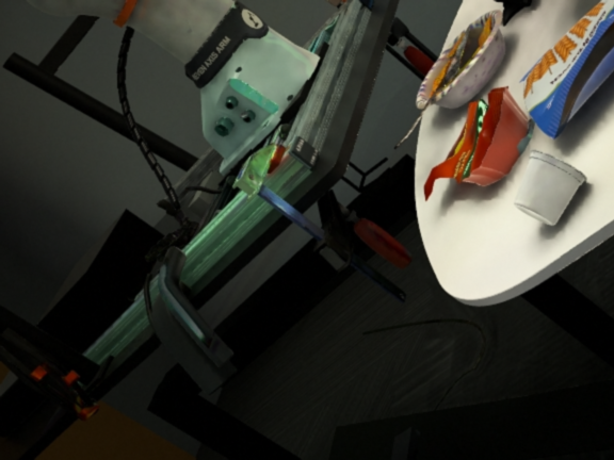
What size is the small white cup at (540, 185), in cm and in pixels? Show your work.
Actual size ≈ 4.1 cm
Endpoints: (523, 177), (570, 200)
Size in the image = √((570 − 523)² + (200 − 177)²) = 52 px
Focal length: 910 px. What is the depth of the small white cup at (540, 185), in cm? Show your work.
Distance = focal length × actual size / size in the image = 910 × 4.1 / 52 = 71.7 cm
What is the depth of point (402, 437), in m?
2.15
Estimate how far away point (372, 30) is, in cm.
135.1
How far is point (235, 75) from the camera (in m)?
1.22
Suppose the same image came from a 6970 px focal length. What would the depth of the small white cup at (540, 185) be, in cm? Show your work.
Distance = focal length × actual size / size in the image = 6970 × 4.1 / 52 = 549.6 cm
